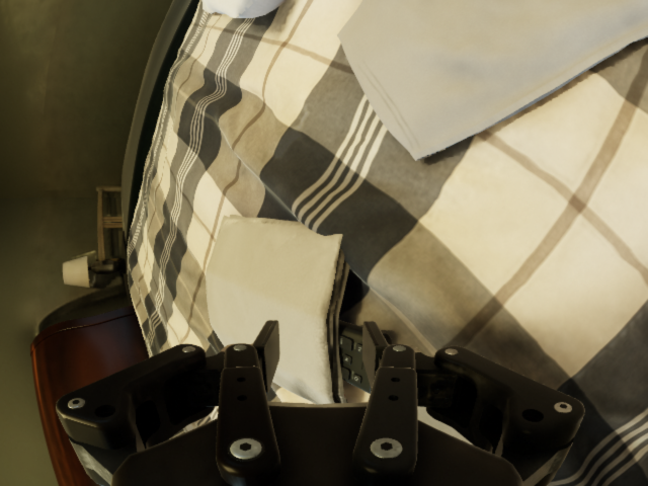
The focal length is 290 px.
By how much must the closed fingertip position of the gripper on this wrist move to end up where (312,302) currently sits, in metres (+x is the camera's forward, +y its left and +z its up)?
(0.072, 0.007, 0.005)

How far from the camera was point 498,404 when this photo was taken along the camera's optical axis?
62 millimetres

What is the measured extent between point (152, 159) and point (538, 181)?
2.852 ft

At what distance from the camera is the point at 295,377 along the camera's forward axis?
23.6 centimetres

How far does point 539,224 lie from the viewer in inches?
5.36

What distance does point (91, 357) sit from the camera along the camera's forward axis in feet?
3.283

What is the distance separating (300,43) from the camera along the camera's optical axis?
252 millimetres

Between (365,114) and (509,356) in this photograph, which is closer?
(509,356)

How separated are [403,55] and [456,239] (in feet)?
0.422

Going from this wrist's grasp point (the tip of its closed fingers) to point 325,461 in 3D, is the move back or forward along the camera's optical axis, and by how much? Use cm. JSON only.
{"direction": "back", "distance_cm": 9.7}

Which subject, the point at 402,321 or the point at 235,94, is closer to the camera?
the point at 402,321

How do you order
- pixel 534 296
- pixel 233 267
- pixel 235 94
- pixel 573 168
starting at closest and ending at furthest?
pixel 573 168
pixel 534 296
pixel 233 267
pixel 235 94

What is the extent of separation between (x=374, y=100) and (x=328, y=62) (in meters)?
0.102

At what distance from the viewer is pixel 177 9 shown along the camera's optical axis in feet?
3.541

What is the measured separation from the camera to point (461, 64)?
5.15 inches

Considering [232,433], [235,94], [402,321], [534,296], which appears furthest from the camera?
[235,94]

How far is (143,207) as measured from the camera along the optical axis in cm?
75.2

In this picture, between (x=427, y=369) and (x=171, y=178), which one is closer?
(x=427, y=369)

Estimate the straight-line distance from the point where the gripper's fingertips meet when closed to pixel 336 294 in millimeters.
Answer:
72

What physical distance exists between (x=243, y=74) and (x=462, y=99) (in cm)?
30.4

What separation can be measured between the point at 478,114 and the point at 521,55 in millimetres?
47

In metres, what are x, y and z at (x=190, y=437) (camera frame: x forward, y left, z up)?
(0.048, 0.030, -0.043)

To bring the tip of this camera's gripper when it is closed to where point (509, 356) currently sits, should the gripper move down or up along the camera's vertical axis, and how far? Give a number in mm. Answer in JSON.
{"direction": "down", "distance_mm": 22}

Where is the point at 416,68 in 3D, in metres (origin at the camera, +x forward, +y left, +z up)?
(0.153, -0.060, 0.112)

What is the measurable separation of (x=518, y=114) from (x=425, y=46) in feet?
0.234

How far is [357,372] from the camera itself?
0.203 meters

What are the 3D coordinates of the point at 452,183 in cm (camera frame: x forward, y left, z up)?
(17.5, -8.5, 4.0)
